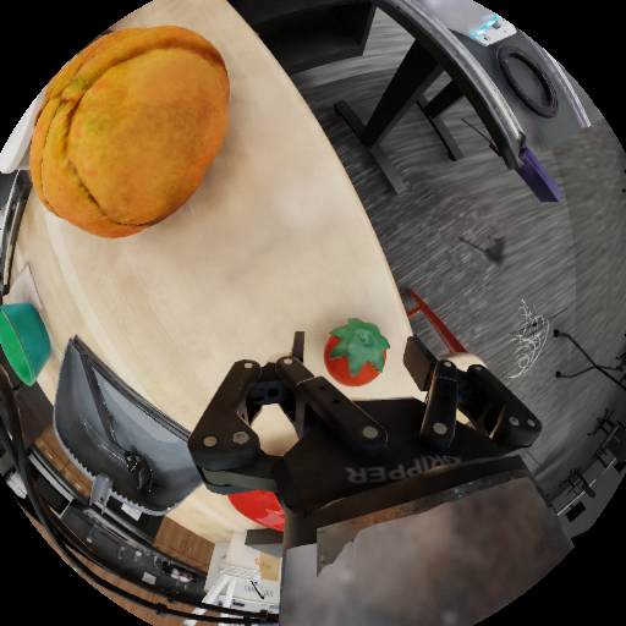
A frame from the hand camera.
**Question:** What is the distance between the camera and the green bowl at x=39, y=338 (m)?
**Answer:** 0.167 metres.

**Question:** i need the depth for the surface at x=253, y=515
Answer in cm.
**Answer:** Depth: 25.3 centimetres.

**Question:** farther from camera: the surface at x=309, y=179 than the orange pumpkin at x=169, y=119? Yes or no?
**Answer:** Yes

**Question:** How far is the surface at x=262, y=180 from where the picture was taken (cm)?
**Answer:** Close to 14.3 centimetres.

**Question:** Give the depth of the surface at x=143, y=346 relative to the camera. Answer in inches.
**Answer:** I'd estimate 7.4 inches.

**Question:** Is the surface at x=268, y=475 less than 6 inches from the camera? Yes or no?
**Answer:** Yes

